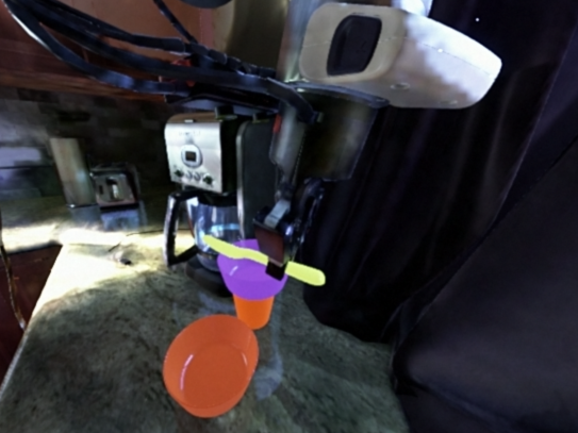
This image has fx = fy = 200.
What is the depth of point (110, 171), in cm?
83.1
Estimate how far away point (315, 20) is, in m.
0.11
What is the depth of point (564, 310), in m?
0.18
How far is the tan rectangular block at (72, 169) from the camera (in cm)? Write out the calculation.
True span ≈ 27.3 cm
Opposite edges: (63, 138), (82, 204)
Span in the image = √((82 − 63)² + (204 − 138)²) = 69 px
Depth = focal length × true span / span in the image = 200 × 27.3 / 69 = 79.1 cm
